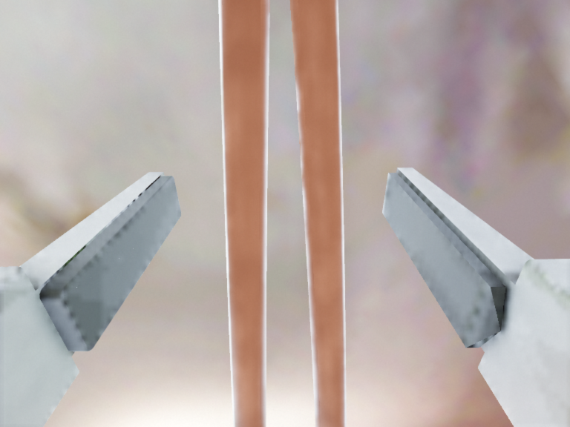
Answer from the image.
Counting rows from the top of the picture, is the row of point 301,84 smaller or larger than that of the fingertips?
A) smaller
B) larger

A

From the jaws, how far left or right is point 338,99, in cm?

Right 1.5 centimetres

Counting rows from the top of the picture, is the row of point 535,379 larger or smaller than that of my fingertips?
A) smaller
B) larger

B

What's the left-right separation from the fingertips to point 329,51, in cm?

Right 1.2 centimetres

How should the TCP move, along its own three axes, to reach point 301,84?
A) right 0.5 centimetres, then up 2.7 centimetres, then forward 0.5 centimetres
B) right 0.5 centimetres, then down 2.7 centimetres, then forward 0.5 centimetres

A

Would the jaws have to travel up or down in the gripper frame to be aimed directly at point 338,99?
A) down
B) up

B

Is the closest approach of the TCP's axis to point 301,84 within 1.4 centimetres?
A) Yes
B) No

B

